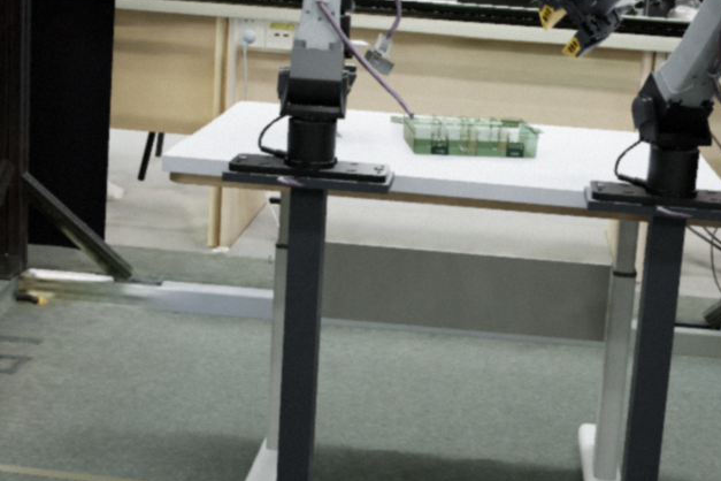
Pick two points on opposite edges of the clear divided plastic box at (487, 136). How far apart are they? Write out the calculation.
True span ≈ 21.1 cm
Edges: (403, 133), (540, 139)
Span in pixels = √((540 − 403)² + (139 − 133)²) = 137 px
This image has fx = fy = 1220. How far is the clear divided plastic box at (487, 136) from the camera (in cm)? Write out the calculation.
Distance = focal length × true span / span in pixels = 1220 × 21.1 / 137 = 187.9 cm
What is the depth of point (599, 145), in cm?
199.0
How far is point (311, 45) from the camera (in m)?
1.553
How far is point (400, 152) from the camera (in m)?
1.823
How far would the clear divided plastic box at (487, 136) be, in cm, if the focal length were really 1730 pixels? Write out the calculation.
Distance = focal length × true span / span in pixels = 1730 × 21.1 / 137 = 266.4 cm
